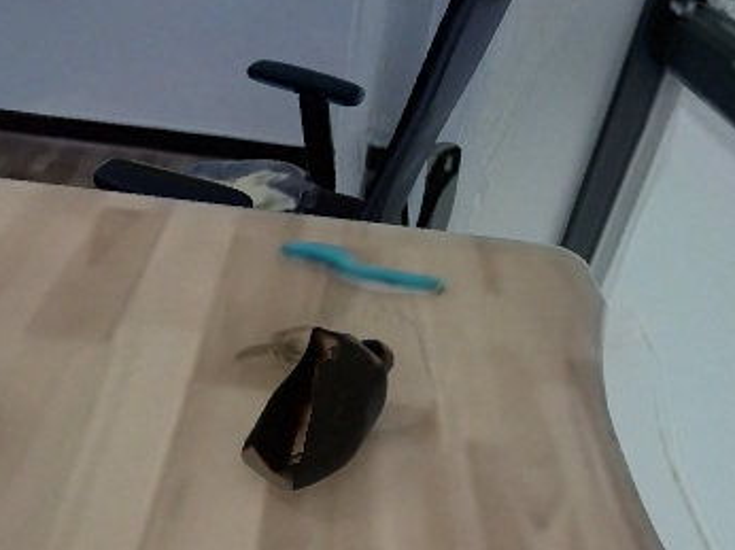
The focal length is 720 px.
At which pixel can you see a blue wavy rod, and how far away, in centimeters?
(332, 258), 78.9 centimeters

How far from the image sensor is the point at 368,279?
2.507 ft

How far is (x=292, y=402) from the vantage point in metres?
0.497

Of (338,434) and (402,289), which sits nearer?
(338,434)

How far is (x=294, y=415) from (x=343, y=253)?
330 millimetres

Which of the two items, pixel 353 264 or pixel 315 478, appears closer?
pixel 315 478

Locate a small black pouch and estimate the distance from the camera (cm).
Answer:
[343, 408], 51.5 cm

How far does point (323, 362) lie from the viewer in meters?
0.502

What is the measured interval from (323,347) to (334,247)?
0.316m

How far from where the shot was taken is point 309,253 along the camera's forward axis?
2.592ft

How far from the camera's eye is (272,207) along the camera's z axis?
4.510 feet

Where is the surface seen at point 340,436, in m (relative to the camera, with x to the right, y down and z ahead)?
(-0.019, 0.117, 0.516)

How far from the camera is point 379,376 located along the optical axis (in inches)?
21.80

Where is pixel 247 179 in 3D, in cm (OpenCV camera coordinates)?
(-24.3, -19.3, 145.8)

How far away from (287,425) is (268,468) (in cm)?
3.5

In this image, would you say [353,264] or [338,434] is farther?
[353,264]

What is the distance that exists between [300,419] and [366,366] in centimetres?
7.5

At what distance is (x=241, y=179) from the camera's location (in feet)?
4.792

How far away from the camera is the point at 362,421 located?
532 mm
